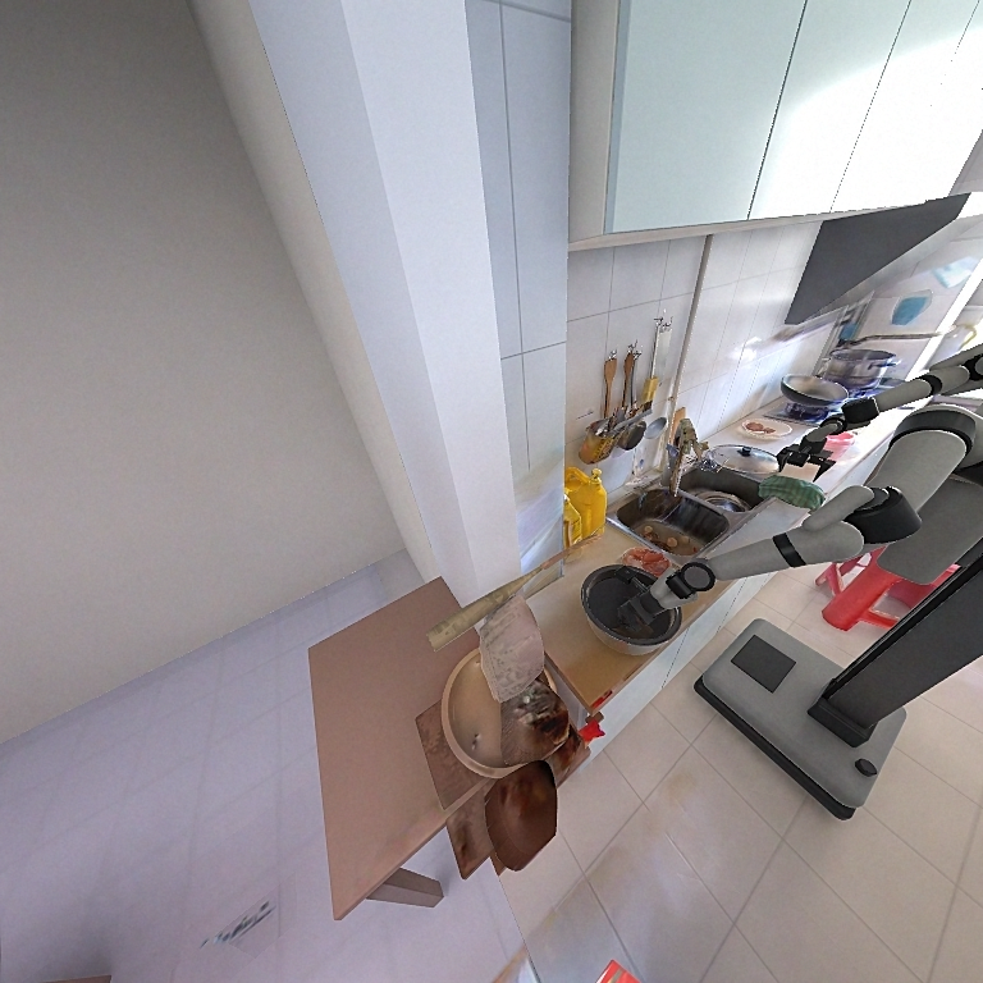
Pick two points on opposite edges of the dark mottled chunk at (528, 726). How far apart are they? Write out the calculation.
True size ≈ 17.7 cm
Edge pixels: (500, 747), (563, 701)
Apparent size = √((563 - 500)² + (747 - 701)²) = 78 px
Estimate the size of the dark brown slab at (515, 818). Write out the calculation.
True size ≈ 14.8 cm
Edge pixels: (487, 828), (557, 805)
Apparent size = √((557 - 487)² + (828 - 805)²) = 74 px
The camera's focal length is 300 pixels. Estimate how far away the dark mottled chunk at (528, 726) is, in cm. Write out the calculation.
Distance = focal length · true size / apparent size = 300 · 17.7 / 78 = 68.1 cm
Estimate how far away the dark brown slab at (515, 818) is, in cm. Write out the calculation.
Distance = focal length · true size / apparent size = 300 · 14.8 / 74 = 60.0 cm
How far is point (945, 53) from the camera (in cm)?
77.2
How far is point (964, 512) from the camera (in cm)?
63.6
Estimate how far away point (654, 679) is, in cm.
111.5
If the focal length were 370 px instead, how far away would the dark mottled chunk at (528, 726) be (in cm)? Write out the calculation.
Distance = focal length · true size / apparent size = 370 · 17.7 / 78 = 84.0 cm
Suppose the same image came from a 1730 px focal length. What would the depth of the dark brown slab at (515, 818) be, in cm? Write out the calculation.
Distance = focal length · true size / apparent size = 1730 · 14.8 / 74 = 346.0 cm
